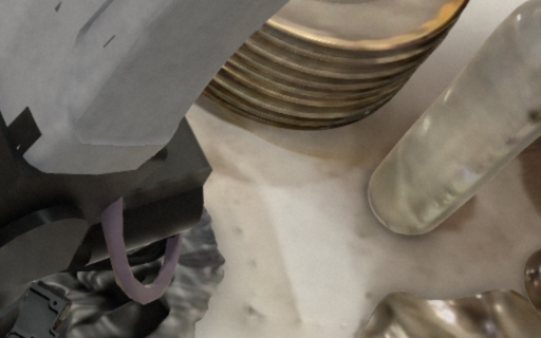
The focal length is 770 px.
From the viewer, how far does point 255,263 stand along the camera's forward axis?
0.684 meters

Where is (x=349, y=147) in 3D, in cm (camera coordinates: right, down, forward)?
(7.8, -2.2, 77.5)

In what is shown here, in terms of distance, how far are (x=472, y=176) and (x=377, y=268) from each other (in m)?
0.137

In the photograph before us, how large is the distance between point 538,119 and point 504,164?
76 mm

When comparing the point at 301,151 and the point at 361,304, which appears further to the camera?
the point at 301,151

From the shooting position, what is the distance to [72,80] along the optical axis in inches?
8.42

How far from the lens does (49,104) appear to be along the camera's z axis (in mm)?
218

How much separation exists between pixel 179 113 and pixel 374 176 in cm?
51.0

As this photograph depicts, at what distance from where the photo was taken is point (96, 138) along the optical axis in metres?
0.227

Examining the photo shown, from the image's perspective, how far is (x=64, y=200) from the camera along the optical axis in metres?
0.254

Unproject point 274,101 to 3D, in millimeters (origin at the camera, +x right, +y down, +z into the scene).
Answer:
(3, -59, 677)

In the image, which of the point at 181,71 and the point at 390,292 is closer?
the point at 181,71

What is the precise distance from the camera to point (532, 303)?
75.6 centimetres

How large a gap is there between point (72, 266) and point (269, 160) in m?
0.387

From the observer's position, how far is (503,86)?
54.9 cm

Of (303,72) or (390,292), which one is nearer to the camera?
(303,72)

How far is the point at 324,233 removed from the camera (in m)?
0.721

